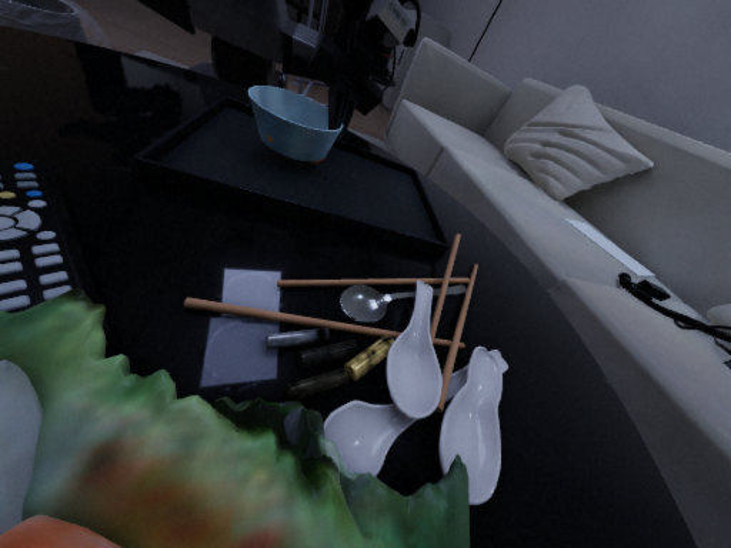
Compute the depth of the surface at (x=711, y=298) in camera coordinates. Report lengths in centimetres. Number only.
71.9

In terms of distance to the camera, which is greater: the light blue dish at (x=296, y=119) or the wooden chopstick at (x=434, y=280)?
light blue dish

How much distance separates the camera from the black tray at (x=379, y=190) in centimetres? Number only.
36.4

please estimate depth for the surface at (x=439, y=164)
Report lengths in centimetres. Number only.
100.5

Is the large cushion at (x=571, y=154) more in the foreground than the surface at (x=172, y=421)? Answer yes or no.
No.

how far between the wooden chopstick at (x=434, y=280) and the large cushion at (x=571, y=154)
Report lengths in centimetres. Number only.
125.0

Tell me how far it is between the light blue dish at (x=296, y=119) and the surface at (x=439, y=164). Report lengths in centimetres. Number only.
84.4

